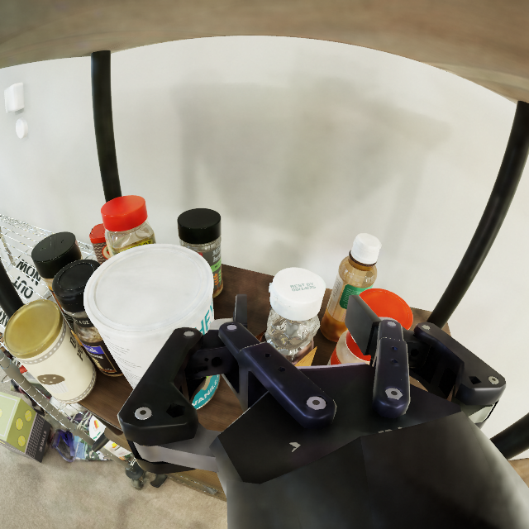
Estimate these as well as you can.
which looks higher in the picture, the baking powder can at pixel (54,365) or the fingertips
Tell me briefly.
The fingertips are higher in the picture.

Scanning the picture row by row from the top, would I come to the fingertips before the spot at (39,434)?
Yes.

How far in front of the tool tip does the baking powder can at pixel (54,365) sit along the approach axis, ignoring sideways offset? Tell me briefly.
Close to 0.01 metres.

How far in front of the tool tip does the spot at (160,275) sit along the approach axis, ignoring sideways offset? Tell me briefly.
Close to 0.04 metres.

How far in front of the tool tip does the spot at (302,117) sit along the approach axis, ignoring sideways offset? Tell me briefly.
Close to 0.27 metres.

